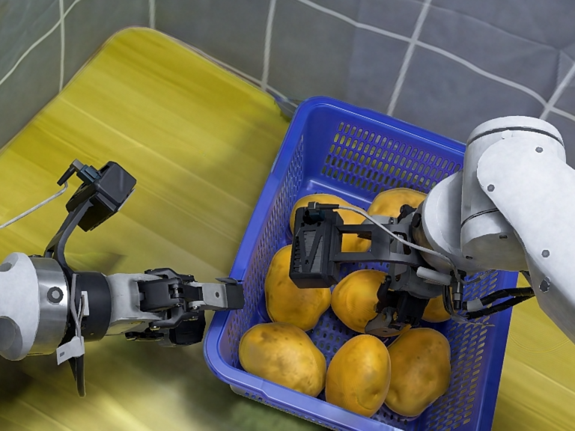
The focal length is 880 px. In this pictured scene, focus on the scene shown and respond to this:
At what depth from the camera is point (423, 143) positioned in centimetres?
93.4

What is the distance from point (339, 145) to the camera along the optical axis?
964 millimetres

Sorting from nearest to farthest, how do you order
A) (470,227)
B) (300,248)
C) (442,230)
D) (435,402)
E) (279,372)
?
(470,227) < (442,230) < (300,248) < (279,372) < (435,402)

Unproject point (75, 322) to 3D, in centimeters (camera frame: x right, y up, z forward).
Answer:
(-15.5, -7.8, 64.4)

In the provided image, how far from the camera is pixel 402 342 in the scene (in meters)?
0.871

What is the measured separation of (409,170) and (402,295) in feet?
0.729

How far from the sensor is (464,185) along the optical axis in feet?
2.153

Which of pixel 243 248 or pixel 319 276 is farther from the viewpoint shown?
pixel 243 248

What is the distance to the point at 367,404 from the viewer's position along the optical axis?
795mm

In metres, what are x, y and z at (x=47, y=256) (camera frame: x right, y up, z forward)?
(-0.198, -0.034, 0.725)

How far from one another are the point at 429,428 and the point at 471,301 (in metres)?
0.214

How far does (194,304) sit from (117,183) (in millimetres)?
120

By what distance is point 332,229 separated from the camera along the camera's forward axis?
0.751m

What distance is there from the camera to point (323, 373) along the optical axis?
0.848m

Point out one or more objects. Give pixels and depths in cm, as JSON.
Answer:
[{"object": "blue plastic basket", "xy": [320, 124], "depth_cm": 94.8}, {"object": "yellow potato", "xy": [370, 373], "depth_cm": 78.7}]

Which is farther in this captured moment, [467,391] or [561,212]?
[467,391]

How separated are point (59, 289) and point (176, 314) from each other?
103mm

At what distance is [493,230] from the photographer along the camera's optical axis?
613 millimetres
